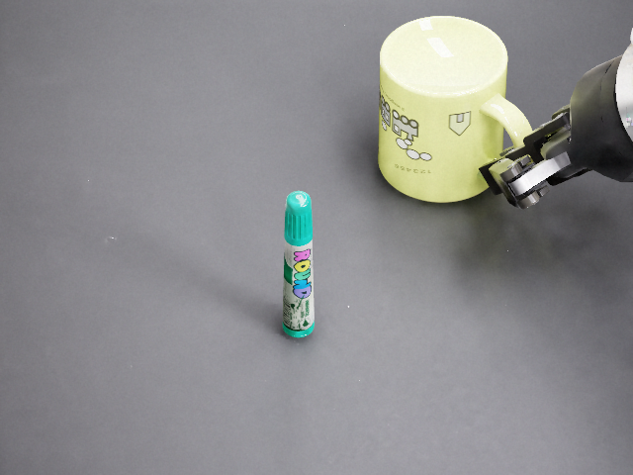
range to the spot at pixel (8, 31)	51 inches
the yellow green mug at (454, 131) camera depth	45 inches
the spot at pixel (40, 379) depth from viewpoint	42 inches
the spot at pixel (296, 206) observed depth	40 inches
